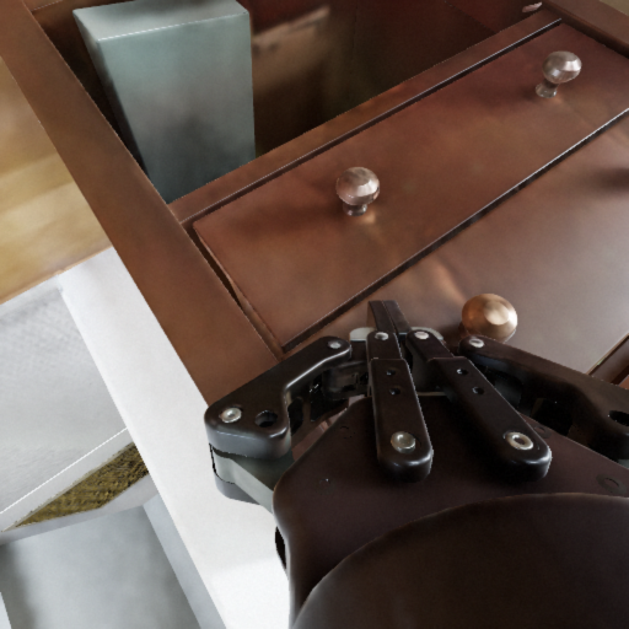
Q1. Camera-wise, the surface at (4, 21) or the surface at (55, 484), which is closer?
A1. The surface at (4, 21)

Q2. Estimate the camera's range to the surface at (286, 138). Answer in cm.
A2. 58.7 centimetres

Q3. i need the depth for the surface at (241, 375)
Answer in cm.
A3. 16.4 centimetres

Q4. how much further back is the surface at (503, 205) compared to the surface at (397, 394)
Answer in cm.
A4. 12.0 centimetres

